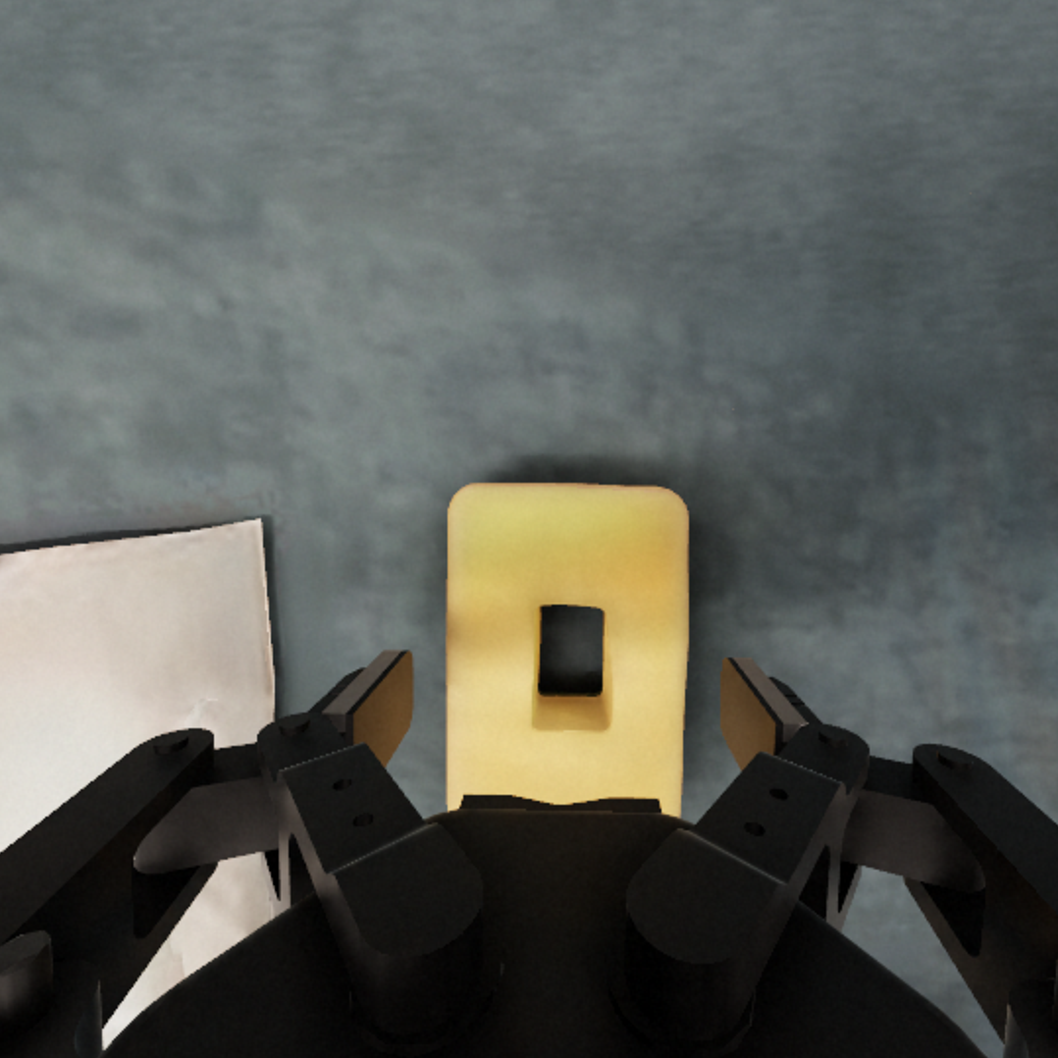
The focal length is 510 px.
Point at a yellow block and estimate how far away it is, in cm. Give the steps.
Position in the image: (558, 758)
Endpoints: (445, 646), (686, 650)
Apparent span = sqrt((686 - 445)**2 + (650 - 646)**2) = 241 px
True span ~ 7.1 cm
Distance from the camera = focal length * true span / apparent span = 510 * 7.1 / 241 = 15.0 cm
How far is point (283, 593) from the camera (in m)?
0.174
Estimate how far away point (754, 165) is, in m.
0.164
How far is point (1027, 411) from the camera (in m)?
0.171
